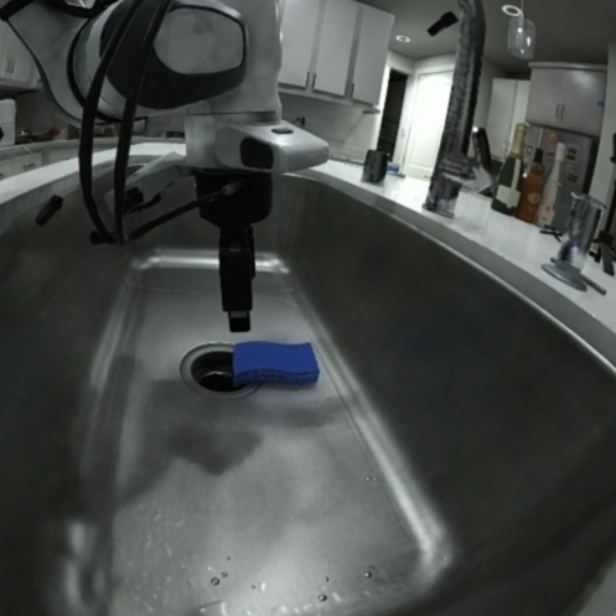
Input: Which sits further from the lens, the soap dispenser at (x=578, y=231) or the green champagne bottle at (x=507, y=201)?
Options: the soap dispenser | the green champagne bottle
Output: the green champagne bottle
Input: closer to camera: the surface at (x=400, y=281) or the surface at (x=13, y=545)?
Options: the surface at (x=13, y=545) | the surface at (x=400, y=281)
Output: the surface at (x=13, y=545)
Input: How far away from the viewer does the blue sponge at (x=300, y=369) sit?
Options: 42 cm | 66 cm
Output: 42 cm
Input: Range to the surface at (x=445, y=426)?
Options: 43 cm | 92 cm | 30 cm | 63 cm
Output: 30 cm
